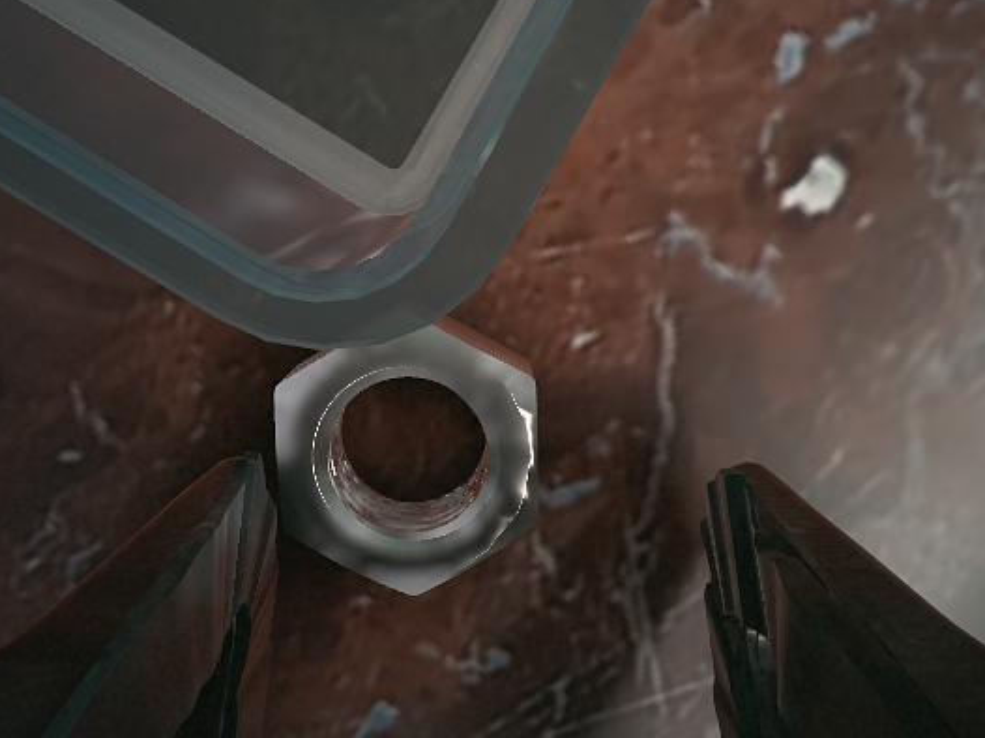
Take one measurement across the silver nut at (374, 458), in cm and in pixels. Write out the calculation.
Actual size: about 2.3 cm
Edges: (277, 465), (537, 448)
Size in the image = sqrt((537 - 277)^2 + (465 - 448)^2) = 261 px
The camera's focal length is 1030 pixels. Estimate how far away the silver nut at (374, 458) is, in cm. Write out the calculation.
Distance = focal length * actual size / size in the image = 1030 * 2.3 / 261 = 9.1 cm
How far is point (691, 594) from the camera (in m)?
0.109
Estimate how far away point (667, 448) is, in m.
0.106
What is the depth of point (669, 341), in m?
0.104
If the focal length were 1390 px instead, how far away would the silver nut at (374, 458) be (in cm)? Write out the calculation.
Distance = focal length * actual size / size in the image = 1390 * 2.3 / 261 = 12.2 cm
